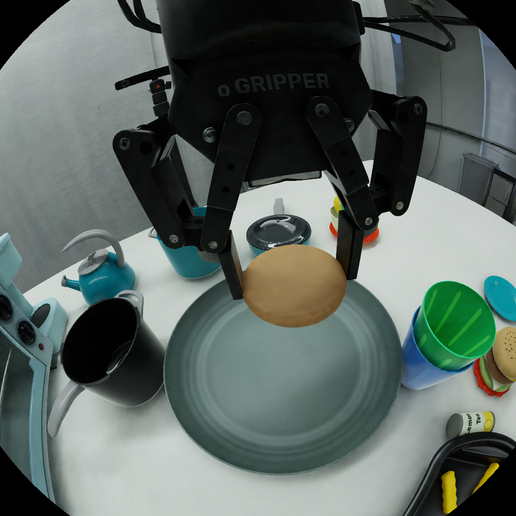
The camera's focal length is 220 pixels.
Q1. What width must the gripper clear to close on the bun located at (286,301), in inches? Just the number.
A1. 2.4

Q2. Is the teal kettle located at (104,279) or the black pot located at (116,363) the nearer one?
A2. black pot

Q3. Which is nearer in depth, the bun located at (286,301) or the small teal plate located at (500,291)?
A3. bun

